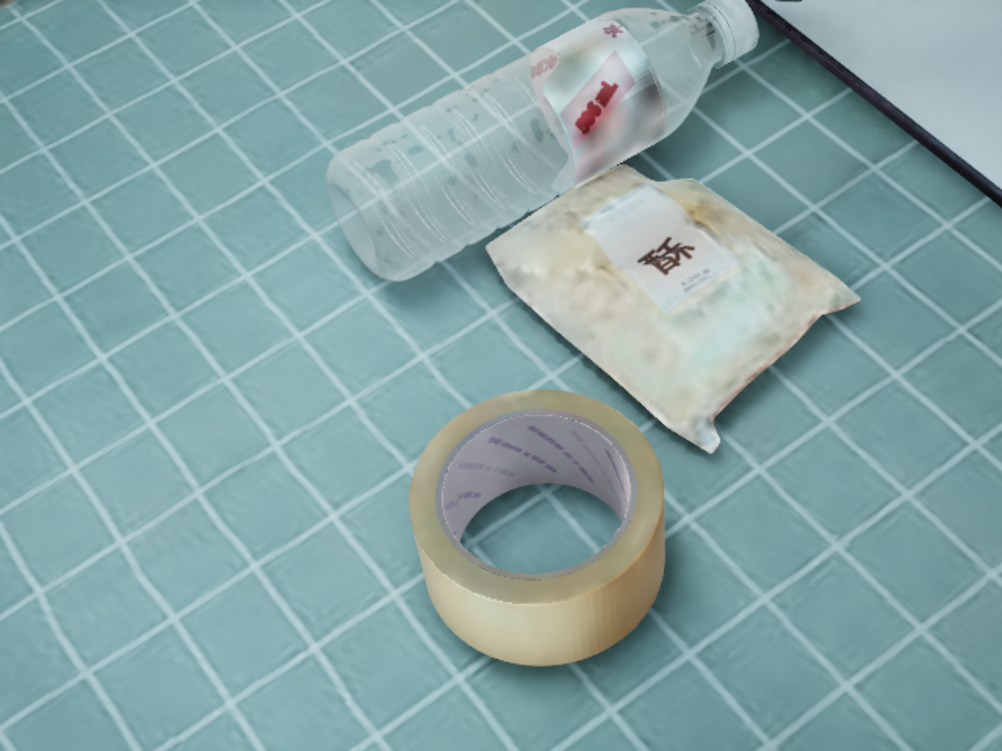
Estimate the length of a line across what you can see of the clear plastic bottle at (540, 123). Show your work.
Actual size ~ 20.1 cm
Opposite edges: (343, 232), (714, 28)
Size in pixels = sqrt((714 - 343)**2 + (232 - 28)**2) = 423 px
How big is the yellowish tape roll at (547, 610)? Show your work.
Actual size ~ 10.9 cm
Opposite edges: (532, 389), (541, 666)
Size in pixels = sqrt((541 - 532)**2 + (666 - 389)**2) = 277 px
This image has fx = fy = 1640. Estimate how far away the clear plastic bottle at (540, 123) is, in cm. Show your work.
Depth = focal length * actual size / size in pixels = 1640 * 20.1 / 423 = 77.9 cm
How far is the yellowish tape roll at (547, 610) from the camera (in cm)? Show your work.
Depth = focal length * actual size / size in pixels = 1640 * 10.9 / 277 = 64.5 cm
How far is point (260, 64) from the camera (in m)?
0.858
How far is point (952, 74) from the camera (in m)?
0.802
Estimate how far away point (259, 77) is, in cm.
85.3
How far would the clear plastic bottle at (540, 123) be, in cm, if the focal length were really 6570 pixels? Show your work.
Depth = focal length * actual size / size in pixels = 6570 * 20.1 / 423 = 312.2 cm
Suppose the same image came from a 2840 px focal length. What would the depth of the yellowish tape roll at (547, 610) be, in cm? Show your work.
Depth = focal length * actual size / size in pixels = 2840 * 10.9 / 277 = 111.8 cm
